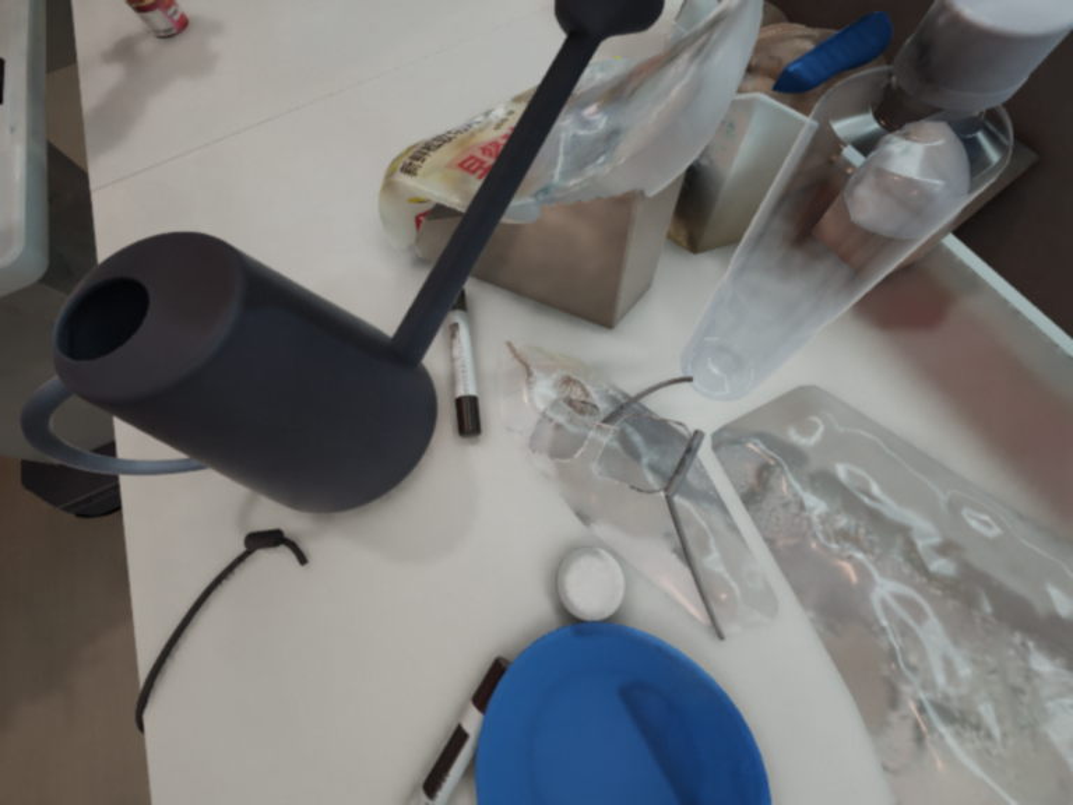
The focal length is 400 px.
Can you estimate how wide the white cap located at 583,594 actually is? In inches, please. Digits only.
1.7
Give me the range from the camera to the spectacles located at 650,440. In inches, please. Digits only.
9.4
The marker located at 463,373 or the watering can located at 143,326: which one is nearer the camera?
watering can
Let me check the distance from the white cap located at 583,594 to the marker located at 463,373. In inches, please. Digits only.
7.1
Find the real distance, not the image one, between the watering can located at 143,326 and the spectacles located at 650,440. In inches, please. Digits only.
9.6
